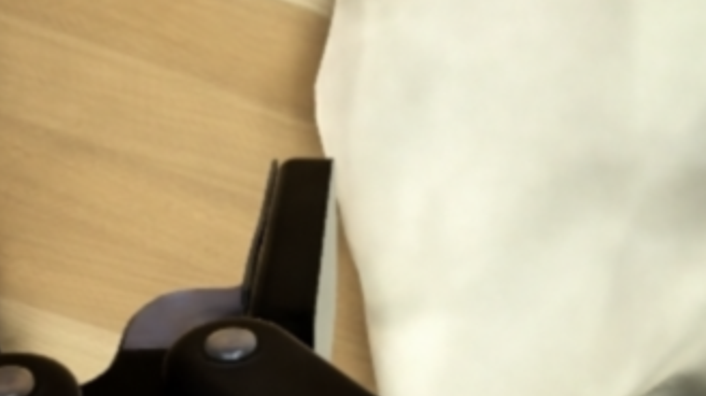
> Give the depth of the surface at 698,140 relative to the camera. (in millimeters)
The surface at 698,140 sits about 265 millimeters away.
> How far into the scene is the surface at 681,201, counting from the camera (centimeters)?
About 27.4 centimeters from the camera.
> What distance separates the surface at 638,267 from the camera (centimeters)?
28.9 centimeters or so.
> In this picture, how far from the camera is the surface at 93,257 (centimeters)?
Depth: 32.6 centimeters.
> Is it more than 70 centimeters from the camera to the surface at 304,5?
No
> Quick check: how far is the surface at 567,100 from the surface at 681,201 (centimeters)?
Looks like 3.4 centimeters.
